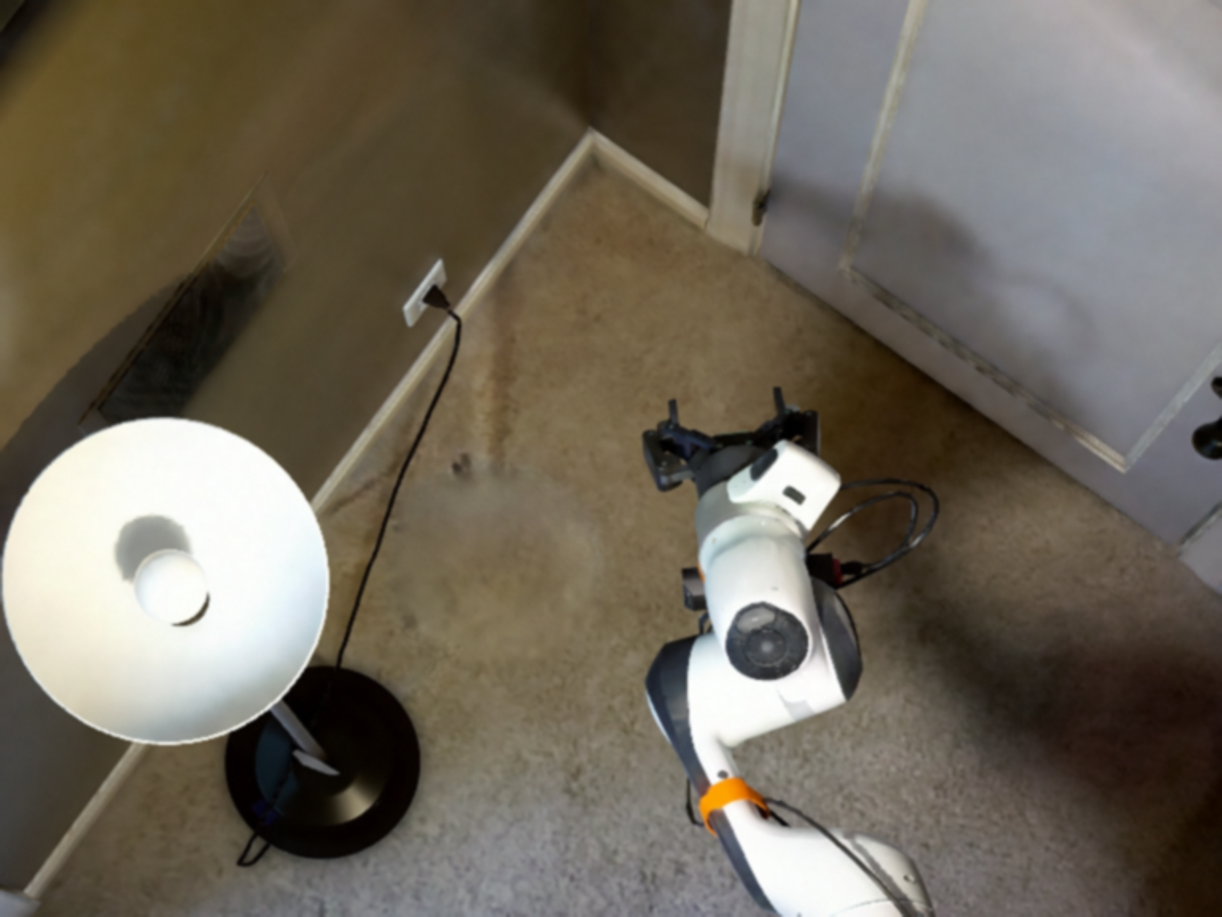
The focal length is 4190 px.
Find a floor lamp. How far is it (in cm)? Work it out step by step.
Location: (121, 580)
Opposite edges: (156, 743), (310, 508)
Span in the image = √((310 - 156)² + (743 - 508)²) = 281 px
True span ≈ 21.1 cm
Distance from the camera = focal length × true span / span in the image = 4190 × 21.1 / 281 = 314.6 cm
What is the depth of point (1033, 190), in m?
3.895
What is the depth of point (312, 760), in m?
4.720
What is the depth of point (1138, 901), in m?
4.841
